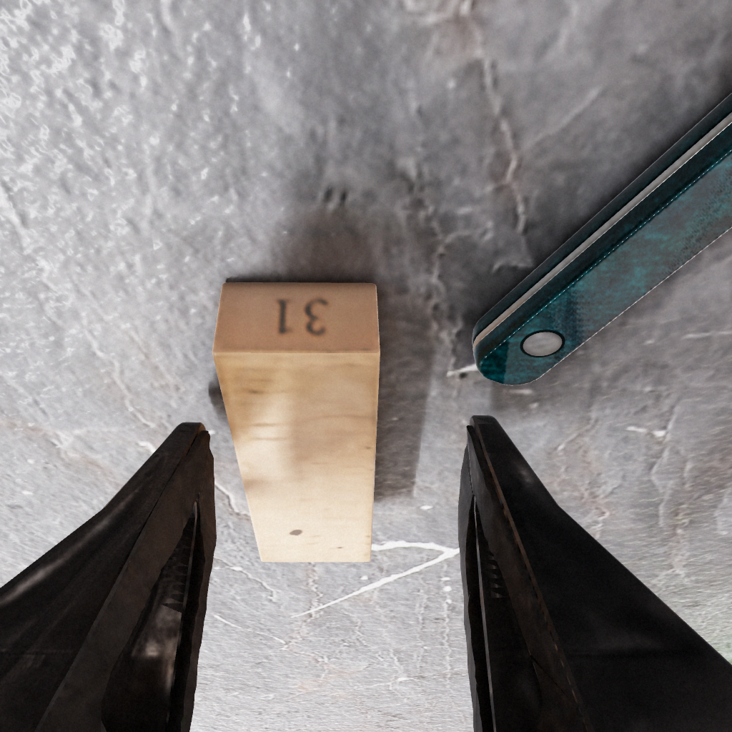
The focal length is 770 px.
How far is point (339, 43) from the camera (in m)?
0.091
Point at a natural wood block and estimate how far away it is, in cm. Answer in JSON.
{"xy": [309, 361], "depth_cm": 11.4}
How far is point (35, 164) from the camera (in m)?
0.104
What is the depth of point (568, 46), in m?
0.091
